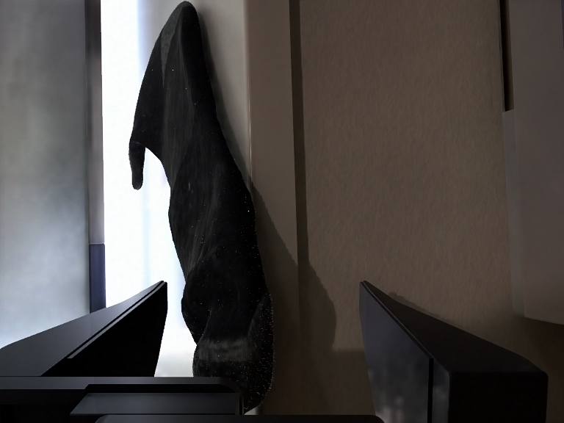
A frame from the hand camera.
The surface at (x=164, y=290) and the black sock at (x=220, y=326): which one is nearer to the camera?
the black sock at (x=220, y=326)
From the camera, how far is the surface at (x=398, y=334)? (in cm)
12.0 cm
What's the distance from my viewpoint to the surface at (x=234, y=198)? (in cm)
15.8 cm
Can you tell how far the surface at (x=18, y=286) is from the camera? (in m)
0.476 m
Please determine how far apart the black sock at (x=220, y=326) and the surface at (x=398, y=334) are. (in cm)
5.3 cm
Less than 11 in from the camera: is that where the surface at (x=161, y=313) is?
yes
